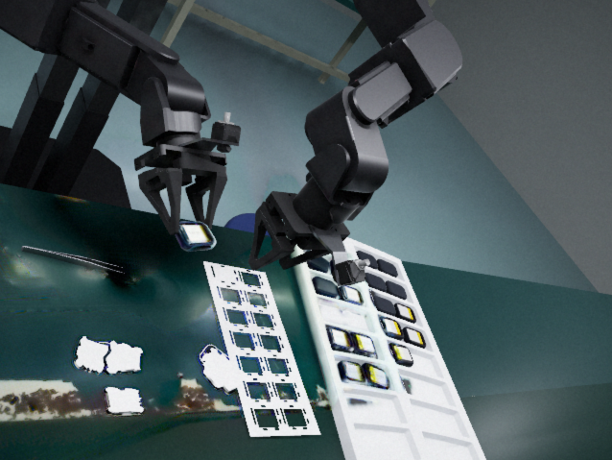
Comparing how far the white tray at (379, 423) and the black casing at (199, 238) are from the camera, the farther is the white tray.
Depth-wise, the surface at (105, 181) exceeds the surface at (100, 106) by 42.5 centimetres.
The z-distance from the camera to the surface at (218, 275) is 86.7 centimetres.
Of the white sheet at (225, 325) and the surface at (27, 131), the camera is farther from the surface at (27, 131).
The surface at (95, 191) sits 157.5 centimetres from the camera.
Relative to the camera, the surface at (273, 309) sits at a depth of 89.0 centimetres.
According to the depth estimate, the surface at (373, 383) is 88.0 centimetres from the camera.
